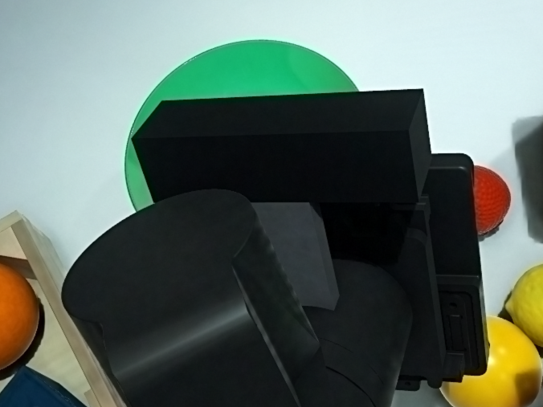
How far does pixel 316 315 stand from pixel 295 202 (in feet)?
0.145

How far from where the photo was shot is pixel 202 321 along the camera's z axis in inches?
8.02

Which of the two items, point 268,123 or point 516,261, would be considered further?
point 516,261

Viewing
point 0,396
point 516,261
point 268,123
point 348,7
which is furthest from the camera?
point 348,7

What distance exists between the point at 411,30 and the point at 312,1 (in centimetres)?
7.9

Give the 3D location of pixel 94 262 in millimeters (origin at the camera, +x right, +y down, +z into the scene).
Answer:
(-49, 17, 243)

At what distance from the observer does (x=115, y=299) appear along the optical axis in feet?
0.727

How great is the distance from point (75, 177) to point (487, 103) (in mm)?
296

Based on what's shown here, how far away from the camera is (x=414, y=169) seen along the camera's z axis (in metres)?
0.254

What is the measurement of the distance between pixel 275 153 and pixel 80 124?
0.411m

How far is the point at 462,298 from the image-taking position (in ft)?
1.125

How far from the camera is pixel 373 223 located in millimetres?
318

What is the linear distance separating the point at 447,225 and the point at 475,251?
0.62 inches

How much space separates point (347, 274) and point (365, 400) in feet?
0.168

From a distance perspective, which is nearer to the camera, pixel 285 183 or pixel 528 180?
pixel 285 183

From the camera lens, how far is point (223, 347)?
0.666 ft

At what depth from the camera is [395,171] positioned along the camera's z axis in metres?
0.257

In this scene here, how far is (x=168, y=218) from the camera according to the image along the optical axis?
24.8 cm

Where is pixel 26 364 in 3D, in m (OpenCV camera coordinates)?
(-0.161, 0.106, 0.575)

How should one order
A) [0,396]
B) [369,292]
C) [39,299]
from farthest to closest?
[39,299], [0,396], [369,292]

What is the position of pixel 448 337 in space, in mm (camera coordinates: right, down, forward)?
(73, 55, 355)

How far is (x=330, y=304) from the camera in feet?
0.974

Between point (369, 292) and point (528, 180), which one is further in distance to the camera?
point (528, 180)
